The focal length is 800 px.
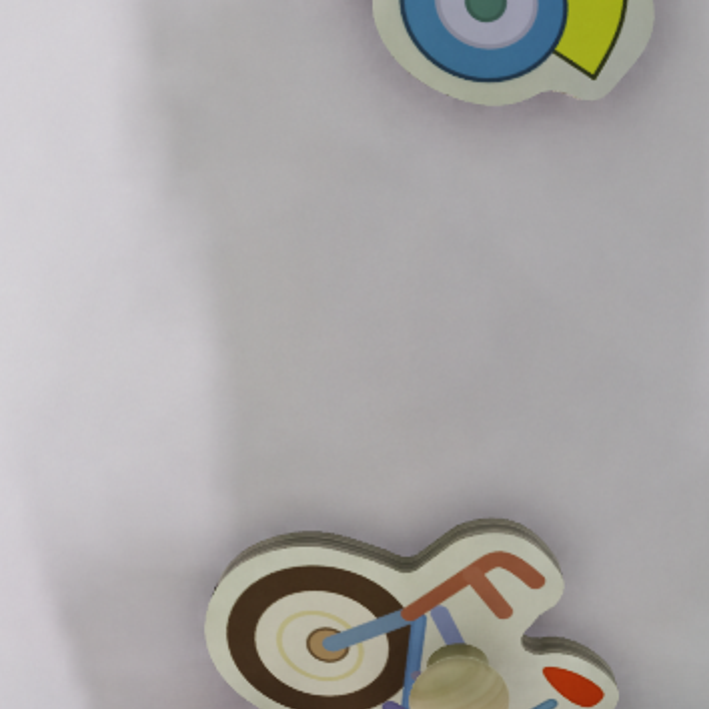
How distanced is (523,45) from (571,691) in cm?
8.1

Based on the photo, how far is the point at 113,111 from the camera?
0.270 feet

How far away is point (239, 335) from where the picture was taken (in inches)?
3.54

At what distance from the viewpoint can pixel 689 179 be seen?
0.080 metres

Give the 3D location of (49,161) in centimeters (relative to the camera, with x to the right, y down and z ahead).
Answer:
(-3.4, -2.3, 8.5)

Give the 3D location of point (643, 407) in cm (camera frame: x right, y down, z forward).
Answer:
(3.4, 0.5, 8.9)

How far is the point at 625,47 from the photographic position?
0.073m

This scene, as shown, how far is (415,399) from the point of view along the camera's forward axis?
0.091 meters

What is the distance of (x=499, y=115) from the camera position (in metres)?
0.080

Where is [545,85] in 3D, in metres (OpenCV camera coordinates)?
(0.018, -0.027, 0.075)

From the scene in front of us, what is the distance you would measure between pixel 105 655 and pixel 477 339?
0.232ft

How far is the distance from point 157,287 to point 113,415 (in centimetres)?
1.7

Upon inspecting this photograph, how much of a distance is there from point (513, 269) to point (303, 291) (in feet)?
0.075

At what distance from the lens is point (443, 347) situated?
0.089 metres

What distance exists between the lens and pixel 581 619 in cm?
9.9

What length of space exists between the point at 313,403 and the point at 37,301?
1.39 inches

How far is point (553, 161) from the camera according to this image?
8.1 centimetres
